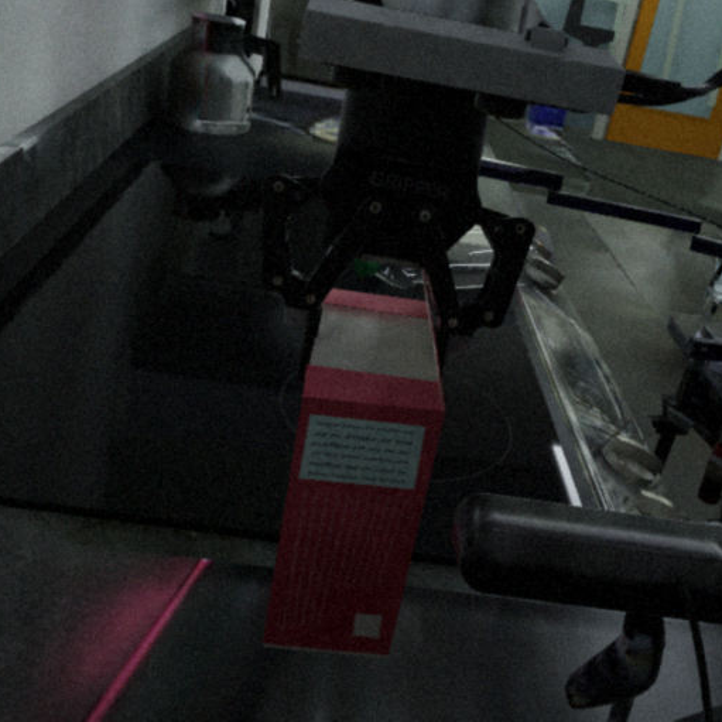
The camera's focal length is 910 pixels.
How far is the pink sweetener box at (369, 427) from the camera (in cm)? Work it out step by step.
Physical span ≈ 18.9 cm
Edge pixels: (333, 652), (390, 297)
Apparent span = √((390 − 333)² + (652 − 297)²) = 360 px
Depth = focal length × physical span ÷ apparent span = 910 × 18.9 ÷ 360 = 47.8 cm
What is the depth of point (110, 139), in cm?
134.3
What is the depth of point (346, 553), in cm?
44.5
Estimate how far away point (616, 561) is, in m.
0.36
